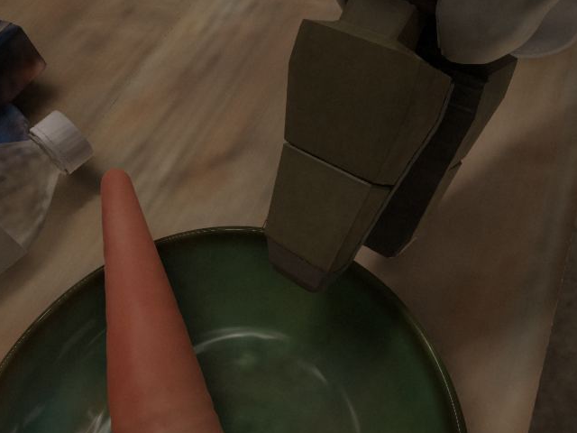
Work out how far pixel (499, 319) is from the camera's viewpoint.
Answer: 26 centimeters
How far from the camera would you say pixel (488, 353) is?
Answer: 25 centimeters
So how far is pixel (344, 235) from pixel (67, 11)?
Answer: 39 centimeters
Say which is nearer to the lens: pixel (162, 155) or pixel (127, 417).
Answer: Pixel (127, 417)
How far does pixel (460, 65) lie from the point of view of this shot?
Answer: 21 centimeters
